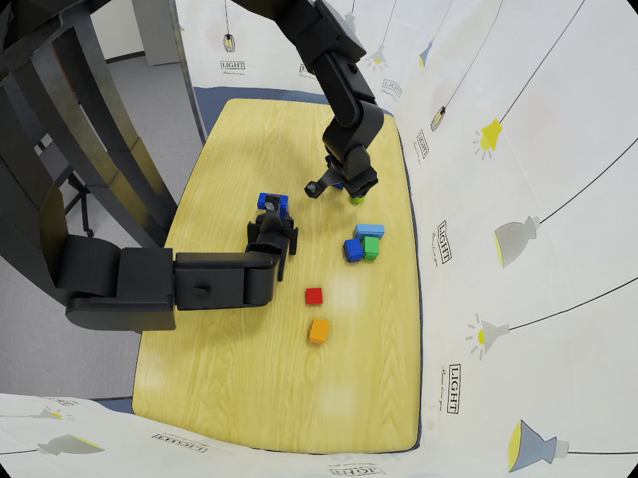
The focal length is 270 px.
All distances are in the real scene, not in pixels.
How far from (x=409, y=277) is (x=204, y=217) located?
504 millimetres

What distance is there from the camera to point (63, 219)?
0.228m

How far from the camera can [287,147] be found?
733mm

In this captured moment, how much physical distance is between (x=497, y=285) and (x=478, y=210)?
13.8cm

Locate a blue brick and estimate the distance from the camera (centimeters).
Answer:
(351,248), 57.0 centimeters

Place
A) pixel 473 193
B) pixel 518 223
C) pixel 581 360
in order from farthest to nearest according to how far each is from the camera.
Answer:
pixel 473 193 > pixel 518 223 > pixel 581 360

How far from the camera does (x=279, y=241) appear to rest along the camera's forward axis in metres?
0.492

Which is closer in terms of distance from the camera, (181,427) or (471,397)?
(471,397)

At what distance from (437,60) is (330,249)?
55.0 centimetres

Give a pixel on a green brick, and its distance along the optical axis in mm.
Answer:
[371, 247], 576 mm

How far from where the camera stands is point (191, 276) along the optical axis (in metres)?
0.338

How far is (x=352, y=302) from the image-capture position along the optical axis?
0.548 metres

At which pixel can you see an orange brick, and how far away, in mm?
(316, 335), 480 mm

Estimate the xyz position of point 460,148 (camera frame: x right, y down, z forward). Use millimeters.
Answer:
(278, -179, 460)

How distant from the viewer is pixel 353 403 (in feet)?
1.482

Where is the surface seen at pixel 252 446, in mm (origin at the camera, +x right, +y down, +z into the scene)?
(-126, 394, 393)

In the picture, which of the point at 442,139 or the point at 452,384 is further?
the point at 442,139

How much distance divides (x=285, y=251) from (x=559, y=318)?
1.429 ft

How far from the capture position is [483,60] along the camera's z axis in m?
0.363

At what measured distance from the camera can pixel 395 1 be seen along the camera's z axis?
512 mm
